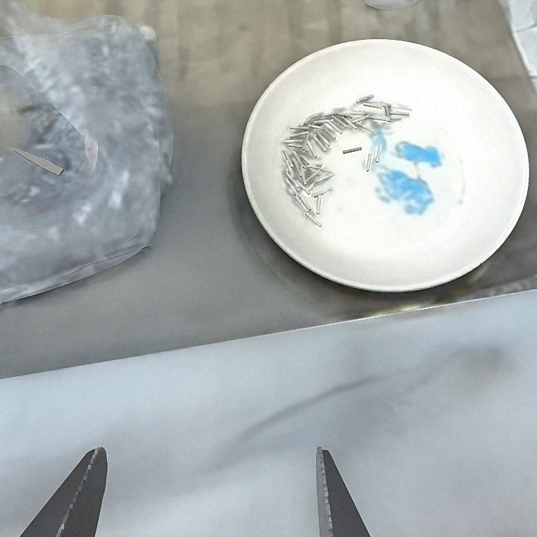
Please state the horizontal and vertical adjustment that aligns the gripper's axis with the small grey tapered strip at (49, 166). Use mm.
It's 93 millimetres left and 20 millimetres down in the gripper's frame.
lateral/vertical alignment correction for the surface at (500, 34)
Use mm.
You'd go 129 millimetres right and 28 millimetres up.
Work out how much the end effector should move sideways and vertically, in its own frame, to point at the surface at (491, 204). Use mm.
In gripper coordinates, pointing the fingers straight at the surface at (491, 204) calls for a shift of 106 millimetres right and 29 millimetres down.
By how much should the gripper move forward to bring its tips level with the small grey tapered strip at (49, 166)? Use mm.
I'd say 186 millimetres.
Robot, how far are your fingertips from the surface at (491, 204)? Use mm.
About 196 millimetres.
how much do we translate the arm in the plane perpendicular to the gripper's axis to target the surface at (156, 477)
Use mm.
Just 32 millimetres left and 102 millimetres down.
